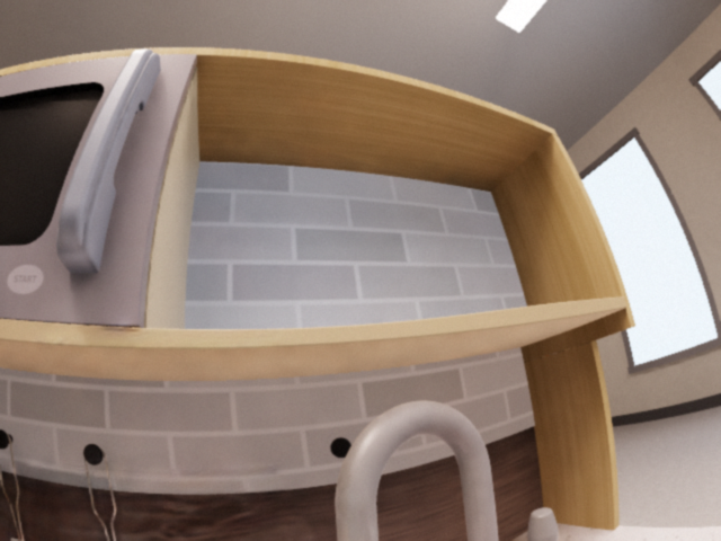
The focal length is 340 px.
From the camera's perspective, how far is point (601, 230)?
0.28 m

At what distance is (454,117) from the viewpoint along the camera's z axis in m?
0.30

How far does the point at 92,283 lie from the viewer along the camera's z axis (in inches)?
4.61

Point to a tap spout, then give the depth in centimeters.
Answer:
[407, 419], 14.7 centimeters

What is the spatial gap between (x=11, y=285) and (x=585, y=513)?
505 mm

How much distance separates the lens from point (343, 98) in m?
0.26

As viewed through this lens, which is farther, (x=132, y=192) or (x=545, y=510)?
(x=545, y=510)

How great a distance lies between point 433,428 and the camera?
15.4 cm

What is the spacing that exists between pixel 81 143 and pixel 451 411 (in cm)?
25.4

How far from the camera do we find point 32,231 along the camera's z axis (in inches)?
4.61

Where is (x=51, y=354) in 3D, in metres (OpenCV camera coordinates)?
(-0.160, 0.043, 0.120)

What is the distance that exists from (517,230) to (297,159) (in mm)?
271

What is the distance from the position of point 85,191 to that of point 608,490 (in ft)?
1.52

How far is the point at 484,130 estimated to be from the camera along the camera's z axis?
0.32 m

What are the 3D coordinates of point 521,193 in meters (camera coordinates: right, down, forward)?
(0.197, -0.095, 0.376)

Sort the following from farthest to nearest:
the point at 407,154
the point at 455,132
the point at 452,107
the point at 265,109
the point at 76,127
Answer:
the point at 407,154 → the point at 455,132 → the point at 452,107 → the point at 265,109 → the point at 76,127

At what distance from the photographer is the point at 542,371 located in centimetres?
34.0

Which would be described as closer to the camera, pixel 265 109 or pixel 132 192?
pixel 132 192
